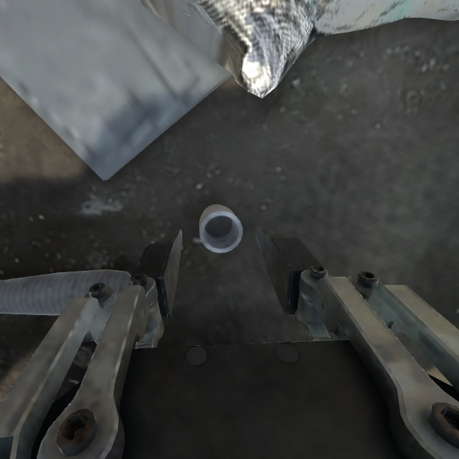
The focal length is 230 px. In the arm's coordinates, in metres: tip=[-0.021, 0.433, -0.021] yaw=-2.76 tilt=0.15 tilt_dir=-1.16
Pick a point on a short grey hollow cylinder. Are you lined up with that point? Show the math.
Short grey hollow cylinder: at (223, 238)
Going straight down, the gripper lands at: (217, 223)
Gap right in the image ≈ 0.004 m
Gap up in the image ≈ -0.010 m
Image right, in the arm's axes = (cos(yaw), sin(yaw)) = (cos(-2.76), sin(-2.76)) = (-0.928, -0.372)
Image up, in the arm's axes = (-sin(yaw), cos(yaw)) = (0.372, -0.928)
Move = gap right * image right + gap up * image up = 0.004 * (-0.928, -0.372) + (-0.010) * (0.372, -0.928) = (-0.007, 0.008) m
Target = tip + move = (-0.021, 0.433) + (-0.007, 0.008) = (-0.028, 0.441) m
Distance to move = sqrt((-0.007)^2 + 0.008^2) = 0.011 m
Lined up (within 0.02 m)? 0.011 < 0.02, so yes
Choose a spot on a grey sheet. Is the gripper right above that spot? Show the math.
Grey sheet: at (145, 78)
Going straight down, the gripper lands at: (217, 223)
Gap right in the image ≈ -0.042 m
Gap up in the image ≈ 0.097 m
Image right, in the arm's axes = (cos(yaw), sin(yaw)) = (cos(-2.76), sin(-2.76)) = (-0.928, -0.372)
Image up, in the arm's axes = (-sin(yaw), cos(yaw)) = (0.372, -0.928)
Move = gap right * image right + gap up * image up = -0.042 * (-0.928, -0.372) + 0.097 * (0.372, -0.928) = (0.075, -0.074) m
Target = tip + move = (-0.021, 0.433) + (0.075, -0.074) = (0.054, 0.359) m
Distance to move = sqrt(0.075^2 + (-0.074)^2) = 0.105 m
Lined up (within 0.02 m)? 0.105 >= 0.02, so no
